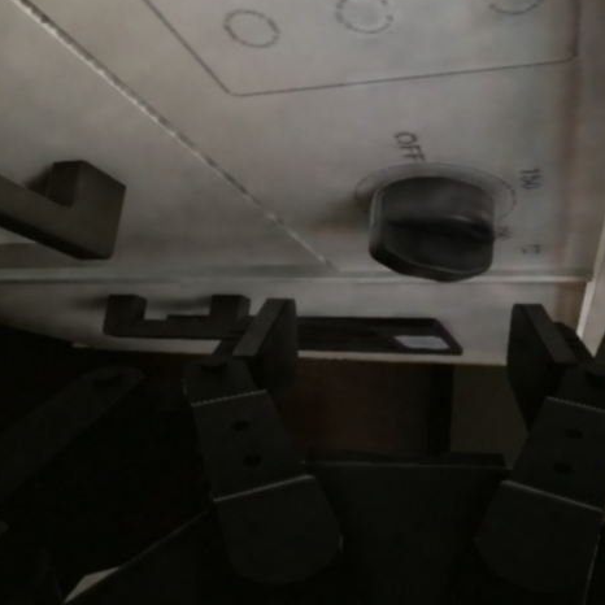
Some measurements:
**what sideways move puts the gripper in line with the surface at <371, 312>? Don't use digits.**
Eighteen millimetres left

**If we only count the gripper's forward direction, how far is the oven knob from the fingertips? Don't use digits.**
Thirty-four millimetres

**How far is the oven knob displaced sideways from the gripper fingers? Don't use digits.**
Twelve millimetres right

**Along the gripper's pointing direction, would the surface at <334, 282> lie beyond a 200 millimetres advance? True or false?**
False

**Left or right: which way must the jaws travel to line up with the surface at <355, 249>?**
Left

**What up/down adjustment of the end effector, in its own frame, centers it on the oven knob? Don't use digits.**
Seventeen millimetres up

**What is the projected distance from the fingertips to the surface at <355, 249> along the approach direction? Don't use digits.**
Ninety-three millimetres

